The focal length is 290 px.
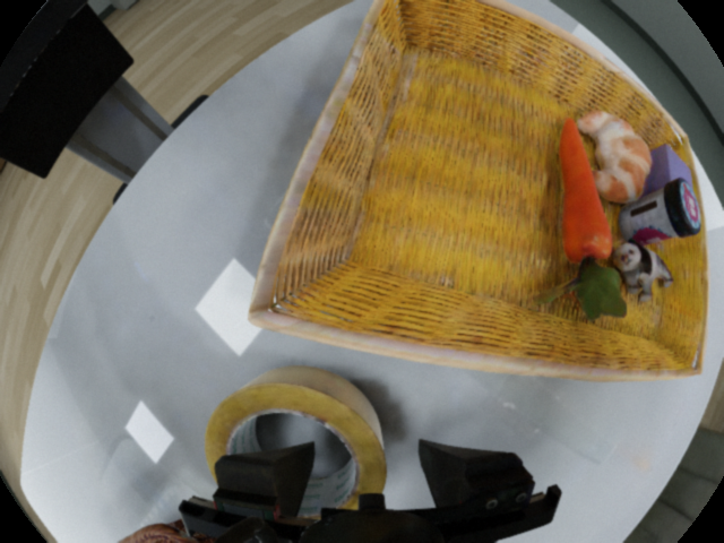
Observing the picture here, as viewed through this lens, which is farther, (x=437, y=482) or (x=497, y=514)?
(x=437, y=482)

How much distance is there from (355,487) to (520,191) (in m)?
0.239

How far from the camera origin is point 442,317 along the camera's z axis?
15.8cm

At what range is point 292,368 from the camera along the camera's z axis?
0.178m

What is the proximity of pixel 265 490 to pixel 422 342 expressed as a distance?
0.333ft

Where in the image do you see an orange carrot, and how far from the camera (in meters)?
(579, 201), 0.167 meters

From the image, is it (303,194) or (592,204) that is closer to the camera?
(303,194)

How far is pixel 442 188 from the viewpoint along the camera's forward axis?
0.655 feet

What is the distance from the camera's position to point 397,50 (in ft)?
0.660

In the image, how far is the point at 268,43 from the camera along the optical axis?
1.090m

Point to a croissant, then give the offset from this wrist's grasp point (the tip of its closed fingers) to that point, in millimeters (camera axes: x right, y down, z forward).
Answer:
(626, 157), offset (240, -224, -2)

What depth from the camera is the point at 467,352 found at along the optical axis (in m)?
0.129

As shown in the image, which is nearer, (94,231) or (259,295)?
(259,295)

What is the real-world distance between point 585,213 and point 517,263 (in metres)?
0.066

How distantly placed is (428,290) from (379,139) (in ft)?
0.387

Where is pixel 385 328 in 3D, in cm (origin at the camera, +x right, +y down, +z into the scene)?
(1.1, 2.8, 13.6)

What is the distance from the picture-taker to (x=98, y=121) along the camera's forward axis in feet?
1.040

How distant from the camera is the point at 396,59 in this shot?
200mm

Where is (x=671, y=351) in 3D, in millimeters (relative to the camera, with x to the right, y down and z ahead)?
(319, 82, 162)
